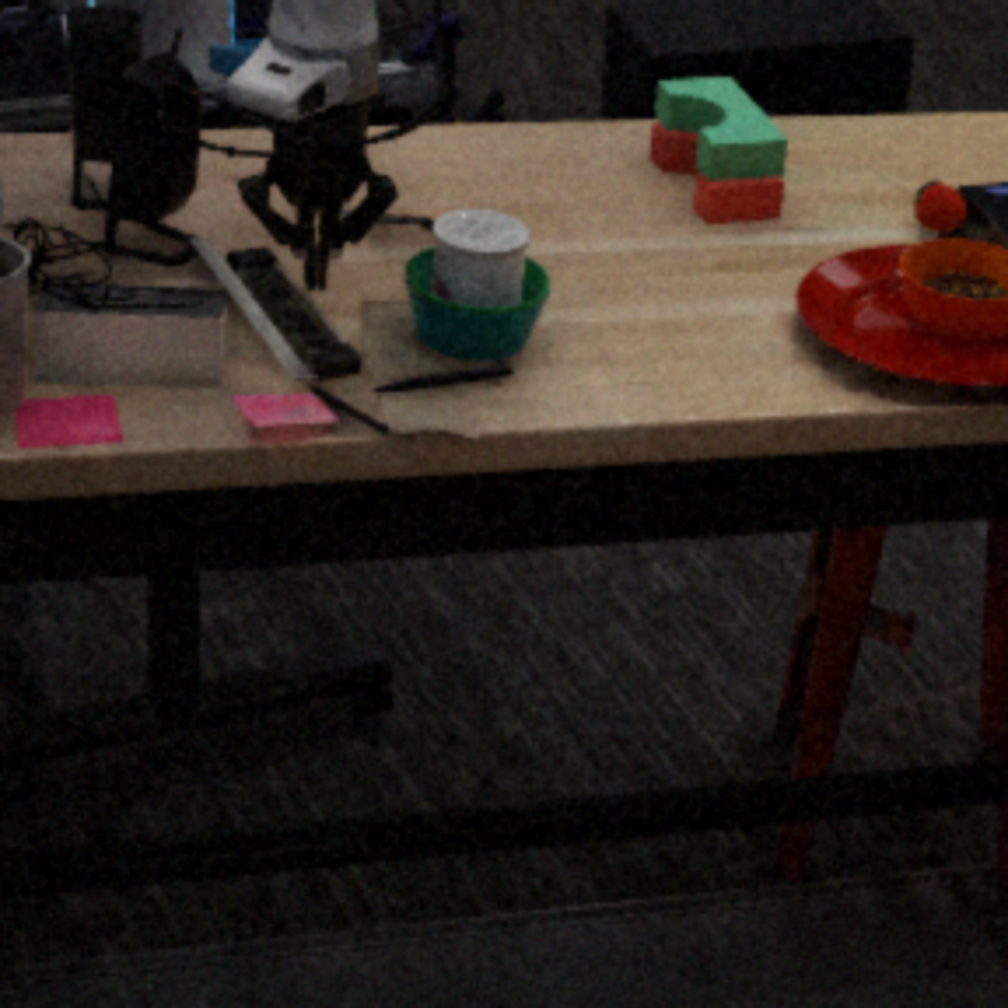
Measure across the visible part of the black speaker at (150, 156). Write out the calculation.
Real size ≈ 17.6 cm
Opposite edges: (150, 60), (150, 262)
Apparent size = 262 - 60 = 202 px
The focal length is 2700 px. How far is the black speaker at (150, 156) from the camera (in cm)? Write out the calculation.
Depth = focal length × real size / apparent size = 2700 × 17.6 / 202 = 235.2 cm
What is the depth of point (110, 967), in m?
3.035
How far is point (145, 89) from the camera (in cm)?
223.4
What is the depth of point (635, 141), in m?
2.639
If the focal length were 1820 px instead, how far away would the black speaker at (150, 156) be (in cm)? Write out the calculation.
Depth = focal length × real size / apparent size = 1820 × 17.6 / 202 = 158.6 cm
